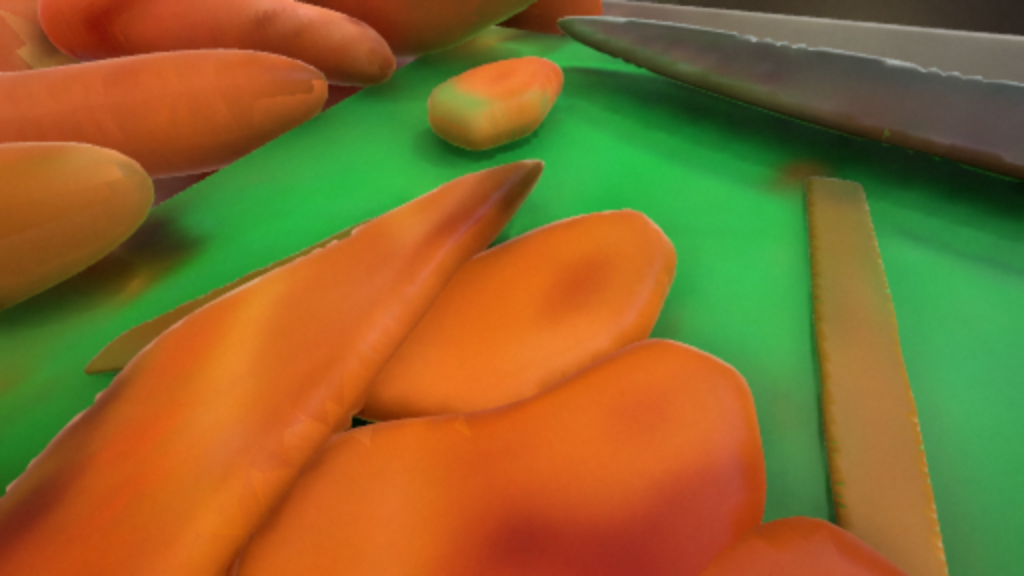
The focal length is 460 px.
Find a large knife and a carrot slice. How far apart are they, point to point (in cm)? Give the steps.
Large knife: pixel (989, 133), depth ≈ 8.3 cm
Carrot slice: pixel (557, 299), depth ≈ 6.7 cm
Difference across the image ≈ 8.4 cm
Depth difference = 8.3 − 6.7 = 1.6 cm
Total distance = √(difference across the image² + depth difference²) = √(8.4² + 1.6²) = 8.6 cm
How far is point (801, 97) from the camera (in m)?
0.10
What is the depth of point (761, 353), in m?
0.07
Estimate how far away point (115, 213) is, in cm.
8.0
